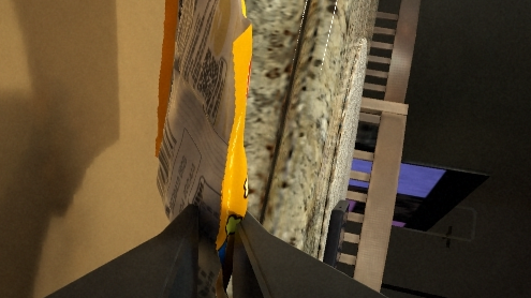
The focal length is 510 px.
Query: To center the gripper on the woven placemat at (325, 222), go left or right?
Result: Right.
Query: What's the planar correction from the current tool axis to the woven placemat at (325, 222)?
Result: Right 11.0 centimetres / down 9.7 centimetres.
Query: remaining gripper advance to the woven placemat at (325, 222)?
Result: ~36.0 centimetres.
